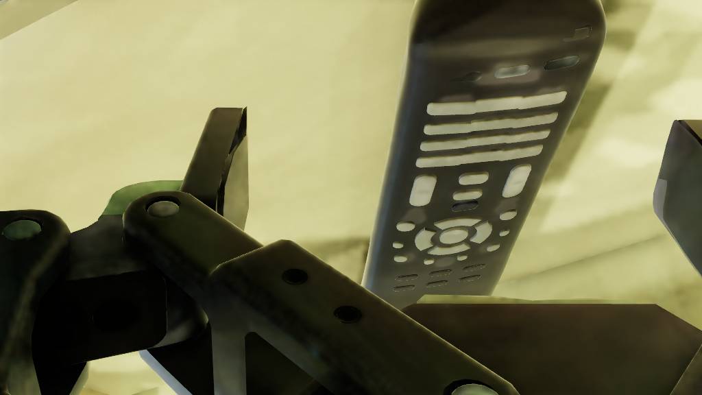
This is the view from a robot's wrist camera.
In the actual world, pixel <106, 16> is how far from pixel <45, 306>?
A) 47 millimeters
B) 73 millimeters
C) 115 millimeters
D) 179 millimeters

C) 115 millimeters

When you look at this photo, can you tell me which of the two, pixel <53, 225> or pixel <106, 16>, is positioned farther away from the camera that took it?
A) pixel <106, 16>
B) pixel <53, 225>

A) pixel <106, 16>

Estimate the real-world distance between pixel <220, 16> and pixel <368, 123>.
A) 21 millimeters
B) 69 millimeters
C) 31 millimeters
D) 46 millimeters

B) 69 millimeters

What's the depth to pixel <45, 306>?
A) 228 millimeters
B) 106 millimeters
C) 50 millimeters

B) 106 millimeters

